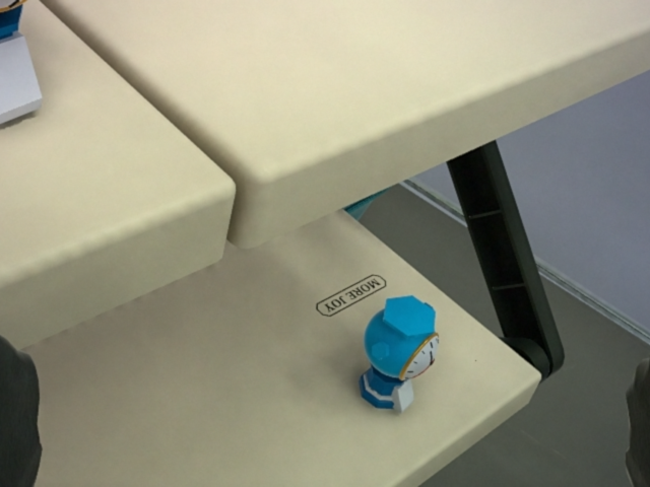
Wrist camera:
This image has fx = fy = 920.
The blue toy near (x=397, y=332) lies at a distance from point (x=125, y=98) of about 21.3 centimeters.
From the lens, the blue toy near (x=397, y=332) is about 36.2 centimeters away.
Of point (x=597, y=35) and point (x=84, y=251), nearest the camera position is point (x=84, y=251).
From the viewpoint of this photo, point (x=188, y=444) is 35.6 centimeters away.
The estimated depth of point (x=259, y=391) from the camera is 38.4 centimeters.
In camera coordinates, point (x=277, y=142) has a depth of 16.7 centimeters.
